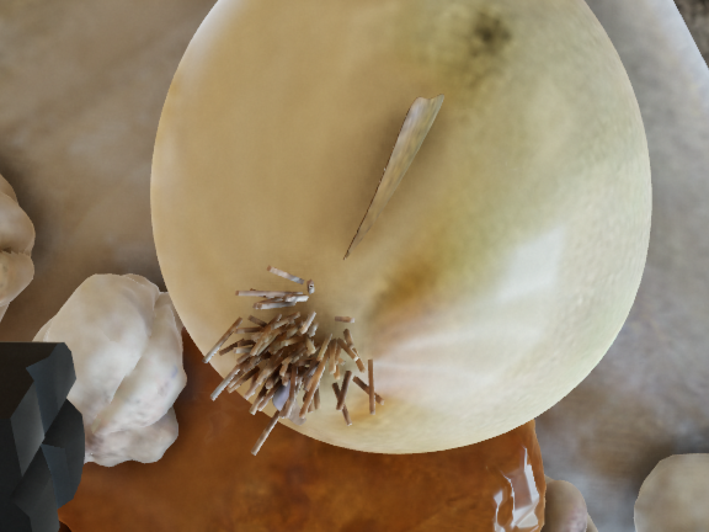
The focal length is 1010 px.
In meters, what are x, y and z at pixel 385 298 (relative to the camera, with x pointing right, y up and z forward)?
(0.004, -0.004, 0.135)

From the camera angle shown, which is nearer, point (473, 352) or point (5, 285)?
point (473, 352)

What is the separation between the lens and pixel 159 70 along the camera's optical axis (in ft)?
0.74

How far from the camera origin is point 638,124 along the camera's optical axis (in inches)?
6.34

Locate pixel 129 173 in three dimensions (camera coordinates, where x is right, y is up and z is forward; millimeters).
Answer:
(-52, 22, 238)

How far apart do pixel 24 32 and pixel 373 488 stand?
11.8 cm

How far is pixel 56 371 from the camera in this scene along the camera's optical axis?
104mm

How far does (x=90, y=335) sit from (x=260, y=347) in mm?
85

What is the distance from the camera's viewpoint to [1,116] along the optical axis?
231 mm

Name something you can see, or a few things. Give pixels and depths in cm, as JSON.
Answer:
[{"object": "onion", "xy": [385, 265], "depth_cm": 13.5}]

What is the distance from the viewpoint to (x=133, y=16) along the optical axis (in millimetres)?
216

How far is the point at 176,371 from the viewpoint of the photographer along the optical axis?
0.696 feet

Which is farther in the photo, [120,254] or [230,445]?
[120,254]

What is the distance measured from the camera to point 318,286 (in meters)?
0.13

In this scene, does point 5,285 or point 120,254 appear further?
point 120,254

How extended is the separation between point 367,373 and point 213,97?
48mm

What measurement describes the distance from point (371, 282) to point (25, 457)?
0.05 metres

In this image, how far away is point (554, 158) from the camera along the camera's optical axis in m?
0.14
